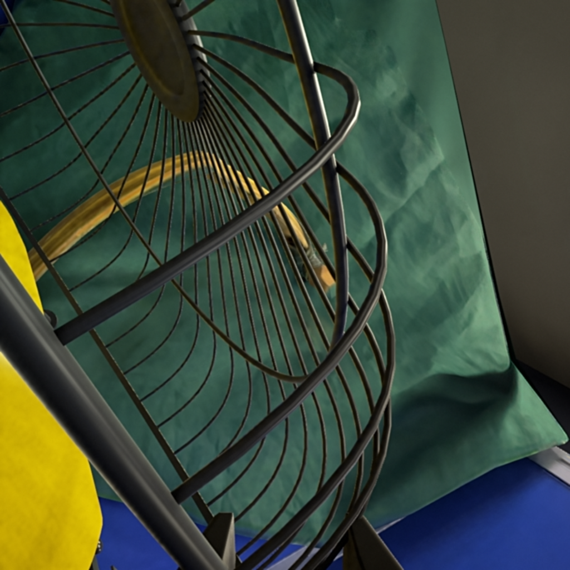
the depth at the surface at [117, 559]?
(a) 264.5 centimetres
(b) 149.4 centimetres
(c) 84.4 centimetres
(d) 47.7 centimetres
(d)
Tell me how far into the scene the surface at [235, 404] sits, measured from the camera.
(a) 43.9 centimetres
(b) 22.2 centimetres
(a)
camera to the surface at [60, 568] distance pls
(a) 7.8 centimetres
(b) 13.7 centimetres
(b)
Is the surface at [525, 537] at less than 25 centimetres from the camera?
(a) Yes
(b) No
(b)
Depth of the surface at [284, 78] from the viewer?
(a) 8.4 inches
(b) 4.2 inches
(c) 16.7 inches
(c)
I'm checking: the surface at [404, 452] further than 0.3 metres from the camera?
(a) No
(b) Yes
(b)
